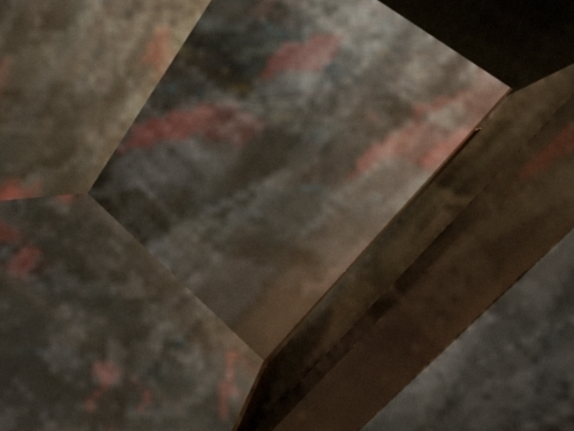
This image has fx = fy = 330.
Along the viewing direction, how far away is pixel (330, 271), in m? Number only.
0.674
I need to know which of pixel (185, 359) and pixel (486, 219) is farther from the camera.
pixel (185, 359)
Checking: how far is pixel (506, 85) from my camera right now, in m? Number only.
0.574
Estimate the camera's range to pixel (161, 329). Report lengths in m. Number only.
0.592
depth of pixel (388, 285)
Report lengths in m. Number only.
0.431
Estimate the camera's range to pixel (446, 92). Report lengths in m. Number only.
0.591
